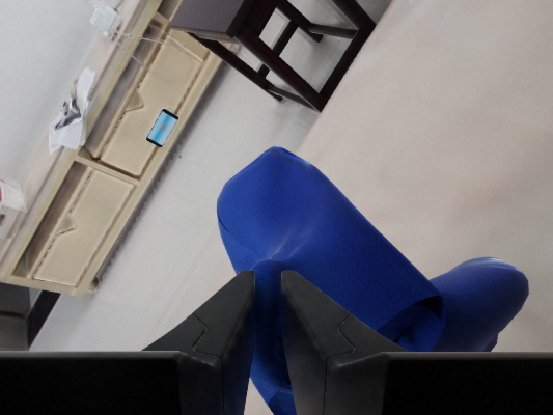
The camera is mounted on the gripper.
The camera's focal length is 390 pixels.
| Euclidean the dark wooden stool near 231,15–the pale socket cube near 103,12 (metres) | 0.96 |
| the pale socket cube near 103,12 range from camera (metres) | 1.47 |
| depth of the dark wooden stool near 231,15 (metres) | 0.79 |
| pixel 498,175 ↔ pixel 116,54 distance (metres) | 1.42 |
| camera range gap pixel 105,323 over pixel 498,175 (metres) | 1.32 |
